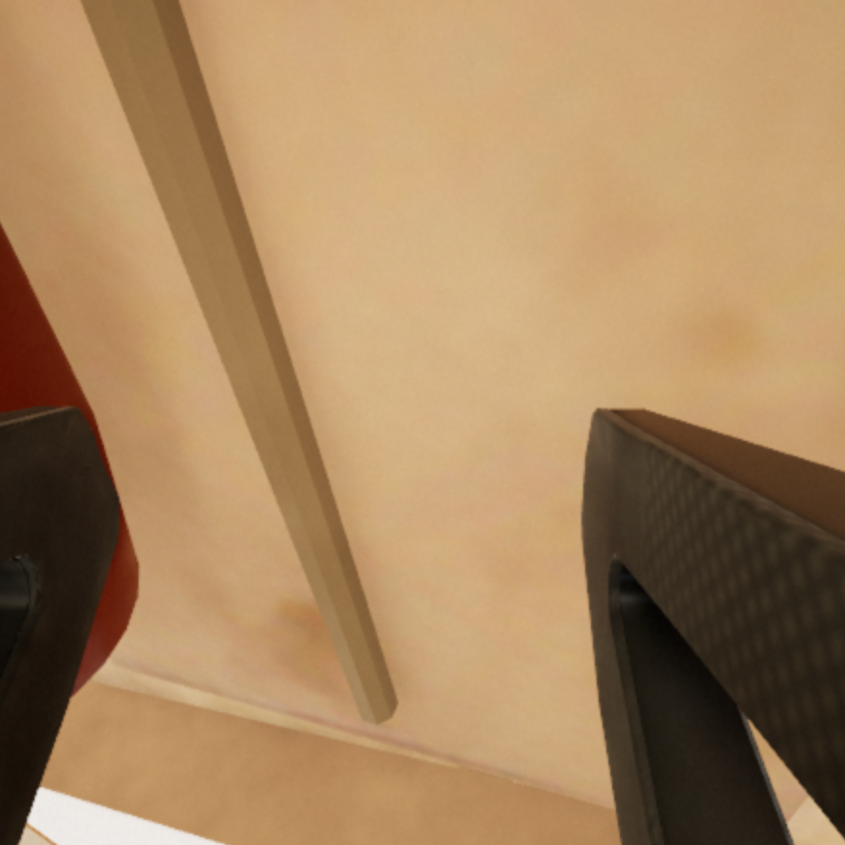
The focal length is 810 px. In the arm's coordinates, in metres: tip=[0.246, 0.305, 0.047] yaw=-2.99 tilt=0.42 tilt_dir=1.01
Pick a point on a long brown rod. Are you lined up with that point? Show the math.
Long brown rod: at (235, 308)
Where the gripper would land: (445, 275)
Offset right in the picture ≈ -0.024 m
Offset up in the picture ≈ -0.004 m
Picture right, in the arm's axes = (cos(yaw), sin(yaw)) = (cos(-2.99), sin(-2.99)) = (-0.989, -0.151)
Picture up, in the arm's axes = (-sin(yaw), cos(yaw)) = (0.151, -0.989)
Move = offset right × picture right + offset up × picture up = -0.024 × (-0.989, -0.151) + (-0.004) × (0.151, -0.989) = (0.023, 0.008) m
Target = tip + move = (0.246, 0.305) + (0.023, 0.008) = (0.269, 0.313) m
Length of the move = √(0.023² + 0.008²) = 0.024 m
Lined up (within 0.02 m)? 0.024 ≥ 0.02, so no
